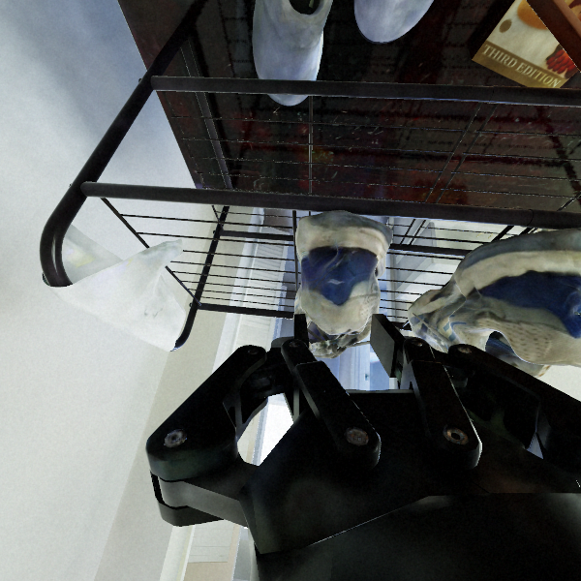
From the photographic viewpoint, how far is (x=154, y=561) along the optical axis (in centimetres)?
88.9

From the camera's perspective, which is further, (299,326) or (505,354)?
(505,354)

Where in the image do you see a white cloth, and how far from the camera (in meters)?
(109,299), 0.272 meters

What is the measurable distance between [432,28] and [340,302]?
16.26 inches

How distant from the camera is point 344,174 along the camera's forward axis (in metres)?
0.566

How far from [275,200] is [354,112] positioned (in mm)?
343

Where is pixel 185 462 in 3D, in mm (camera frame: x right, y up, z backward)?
(-27, -44, -67)

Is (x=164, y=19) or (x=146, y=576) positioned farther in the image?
(x=146, y=576)

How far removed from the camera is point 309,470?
0.211 ft

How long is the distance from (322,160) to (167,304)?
41.1 cm

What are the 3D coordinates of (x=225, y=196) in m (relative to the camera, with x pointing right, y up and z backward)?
(-0.056, 0.082, -0.231)

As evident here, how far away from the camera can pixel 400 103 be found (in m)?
0.428

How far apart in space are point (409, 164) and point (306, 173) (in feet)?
0.687

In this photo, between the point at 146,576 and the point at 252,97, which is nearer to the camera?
the point at 252,97

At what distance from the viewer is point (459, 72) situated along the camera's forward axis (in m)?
0.381

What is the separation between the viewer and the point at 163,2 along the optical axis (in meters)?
0.361

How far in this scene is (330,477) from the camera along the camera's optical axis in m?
0.062

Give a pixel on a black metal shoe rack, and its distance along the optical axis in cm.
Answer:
(109, 140), 27.1 cm

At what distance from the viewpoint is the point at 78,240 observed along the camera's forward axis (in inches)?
10.48
